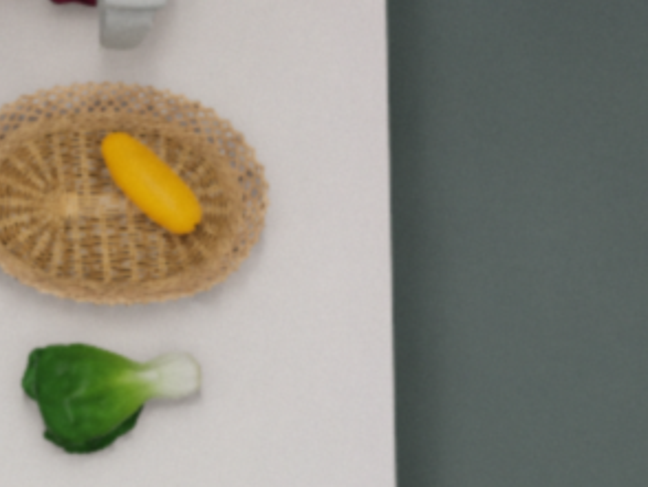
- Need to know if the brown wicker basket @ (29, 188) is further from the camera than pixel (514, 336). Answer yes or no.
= No
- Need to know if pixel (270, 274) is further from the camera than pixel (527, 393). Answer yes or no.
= No
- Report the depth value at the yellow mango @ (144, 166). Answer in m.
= 4.13
